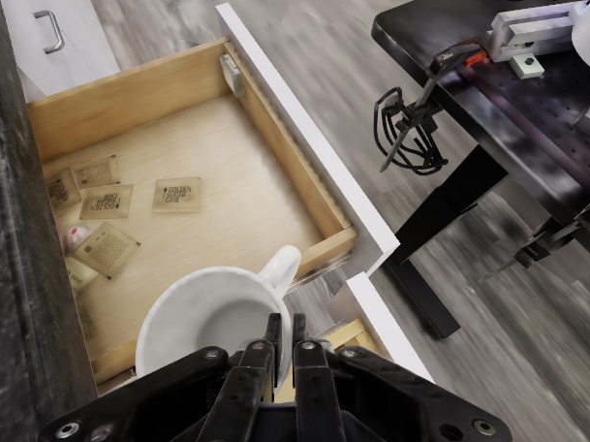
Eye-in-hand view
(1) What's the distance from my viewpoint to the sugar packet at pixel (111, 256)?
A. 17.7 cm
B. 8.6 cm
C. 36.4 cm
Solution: C
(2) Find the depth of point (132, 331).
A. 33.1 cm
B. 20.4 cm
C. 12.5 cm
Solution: A
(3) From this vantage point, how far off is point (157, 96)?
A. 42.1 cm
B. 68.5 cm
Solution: A
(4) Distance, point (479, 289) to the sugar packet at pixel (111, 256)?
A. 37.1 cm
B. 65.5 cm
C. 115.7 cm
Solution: C
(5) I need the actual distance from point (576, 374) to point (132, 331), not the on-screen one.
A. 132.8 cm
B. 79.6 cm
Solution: A
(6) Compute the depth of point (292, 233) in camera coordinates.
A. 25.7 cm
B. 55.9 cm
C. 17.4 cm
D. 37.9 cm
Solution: D
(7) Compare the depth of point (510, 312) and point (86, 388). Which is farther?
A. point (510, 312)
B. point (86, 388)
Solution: A
